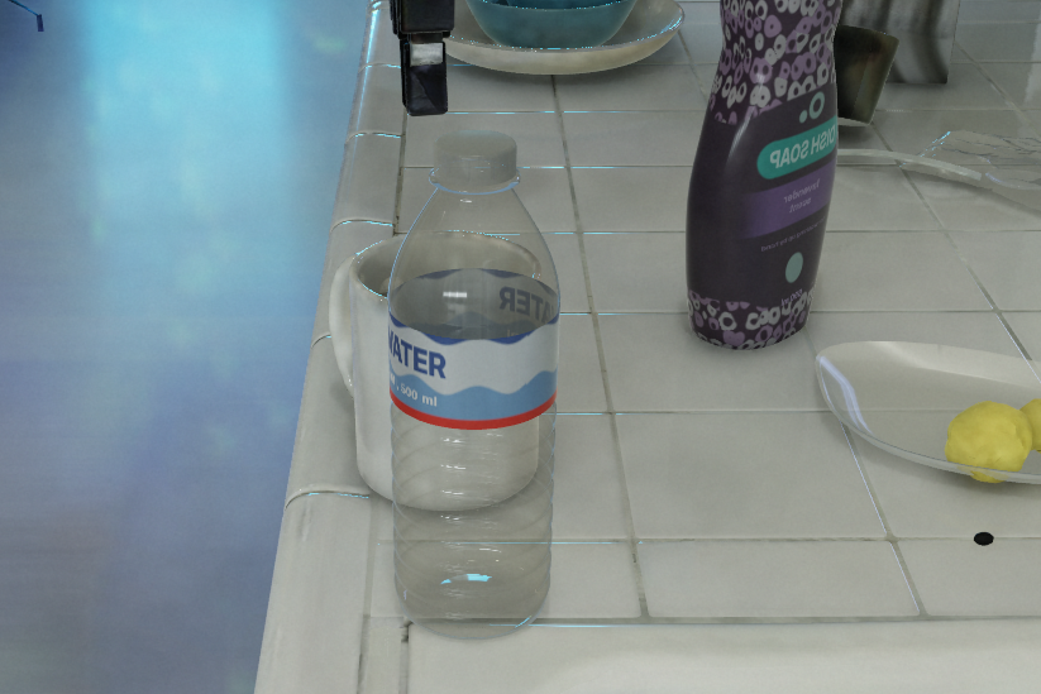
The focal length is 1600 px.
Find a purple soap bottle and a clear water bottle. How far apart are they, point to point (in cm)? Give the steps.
Purple soap bottle: at (738, 164), depth ≈ 78.3 cm
Clear water bottle: at (467, 493), depth ≈ 58.8 cm
Difference across the image ≈ 20.4 cm
Depth difference = 78.3 - 58.8 = 19.5 cm
Distance = √(difference across the image² + depth difference²) = √(20.4² + 19.5²) = 28.2 cm
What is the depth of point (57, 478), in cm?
246.5
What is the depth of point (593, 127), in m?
1.14
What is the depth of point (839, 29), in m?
1.07
